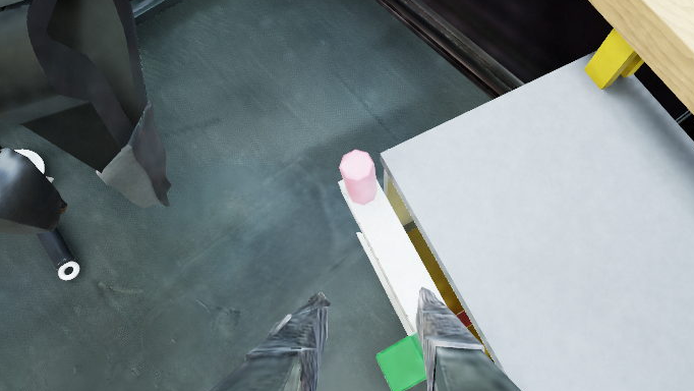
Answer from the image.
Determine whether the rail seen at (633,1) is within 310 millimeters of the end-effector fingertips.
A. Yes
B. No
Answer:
A
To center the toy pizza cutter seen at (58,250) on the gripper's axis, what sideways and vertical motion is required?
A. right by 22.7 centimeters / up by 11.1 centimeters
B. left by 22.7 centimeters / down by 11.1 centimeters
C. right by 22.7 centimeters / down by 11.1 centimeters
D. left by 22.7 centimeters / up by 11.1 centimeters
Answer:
B
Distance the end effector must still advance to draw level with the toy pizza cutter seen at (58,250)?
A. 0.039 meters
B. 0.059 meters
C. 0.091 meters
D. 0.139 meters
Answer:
D
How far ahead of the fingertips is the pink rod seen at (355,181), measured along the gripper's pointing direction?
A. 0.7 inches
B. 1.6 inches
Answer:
B
